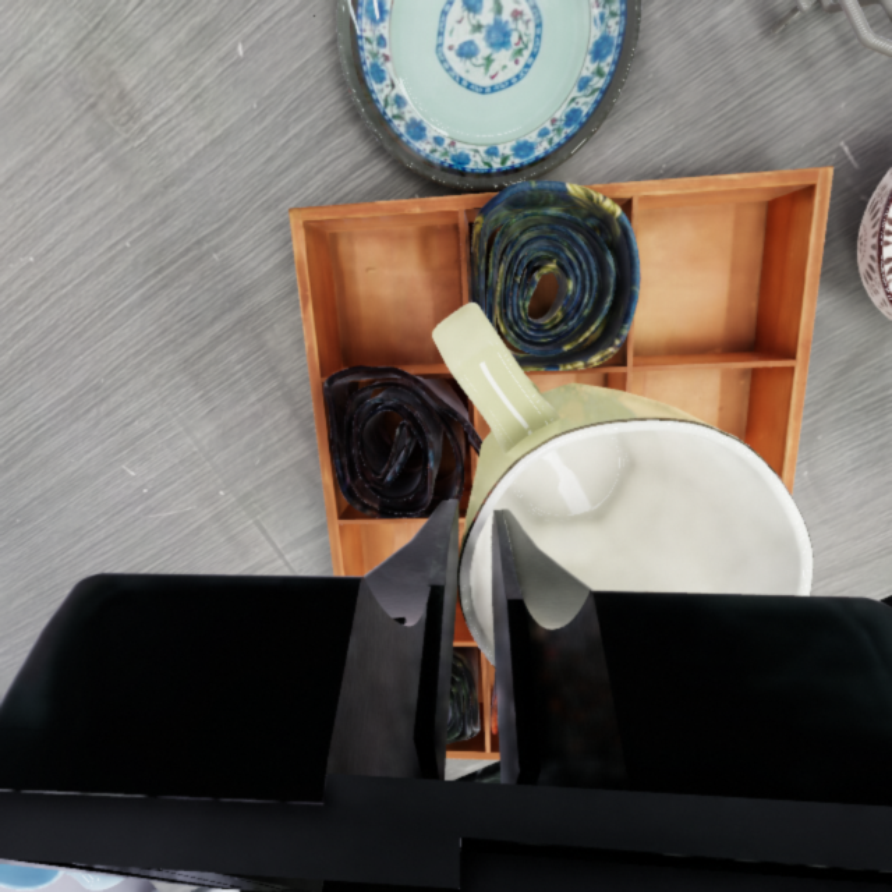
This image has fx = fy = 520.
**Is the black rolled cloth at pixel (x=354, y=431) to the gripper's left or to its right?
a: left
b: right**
a

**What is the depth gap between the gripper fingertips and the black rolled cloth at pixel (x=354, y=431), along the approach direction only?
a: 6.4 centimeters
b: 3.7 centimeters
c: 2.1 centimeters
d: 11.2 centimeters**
d

